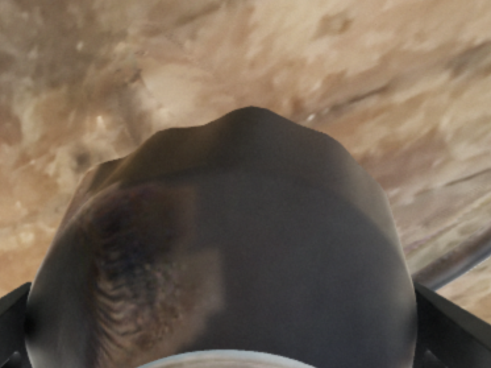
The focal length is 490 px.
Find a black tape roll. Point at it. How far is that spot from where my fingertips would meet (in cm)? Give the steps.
Where the fingertips would meet: at (222, 303), depth ≈ 11.2 cm
Black tape roll: at (257, 206), depth ≈ 8.1 cm
Ahead = object depth - fingertip depth = 8.1 - 11.2 = -3.1 cm
Right of the fingertips ≈ 0.6 cm
Down from the fingertips ≈ -2.6 cm
Straight-line distance = sqrt(ahead^2 + right^2 + down^2) = sqrt((-3.1)^2 + 0.6^2 + (-2.6)^2) = 4.1 cm
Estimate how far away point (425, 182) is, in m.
0.163
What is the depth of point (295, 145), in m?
0.098
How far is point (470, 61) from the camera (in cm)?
14.6
